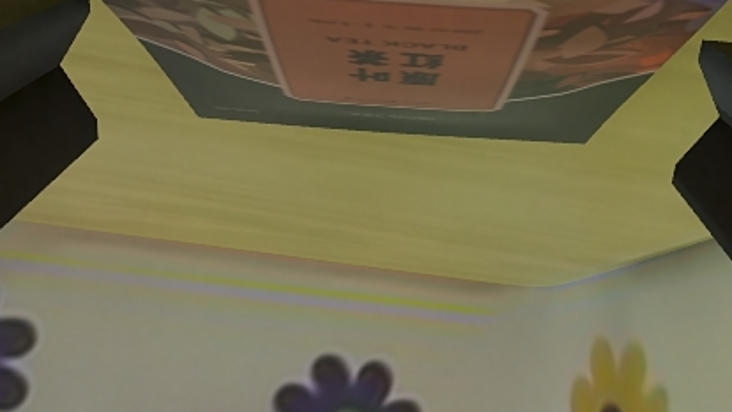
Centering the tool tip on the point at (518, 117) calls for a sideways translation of 2 cm right.
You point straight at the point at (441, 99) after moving 1 cm right and 1 cm down.
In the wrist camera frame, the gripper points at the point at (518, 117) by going down.
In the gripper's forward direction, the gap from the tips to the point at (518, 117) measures 3 cm.
